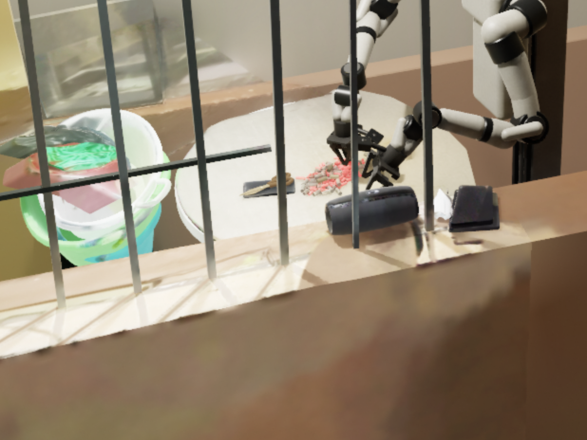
### The black rectangular box seen at (475, 210) and the black cylindrical speaker seen at (382, 212): distance? Use a full sentence.
The black cylindrical speaker seen at (382, 212) lies at a distance from the black rectangular box seen at (475, 210) of about 0.24 meters.

### depth from camera for point (369, 53)
Use a full sentence.
From the lens, point (369, 53) is about 3.60 meters away.

### Estimate depth: the black rectangular box seen at (475, 210). Use a full sentence.
The distance from the camera to the black rectangular box seen at (475, 210) comes out to 3.19 meters.

### how far is point (122, 32) from point (369, 53) in real life
Use a full sentence.
Measured point to point, point (369, 53) and point (122, 32) are 0.76 meters apart.

### Which one is more distant from the lens: point (122, 32) or point (331, 202)? Use a full sentence.
Between point (122, 32) and point (331, 202), the more distant from the lens is point (122, 32).

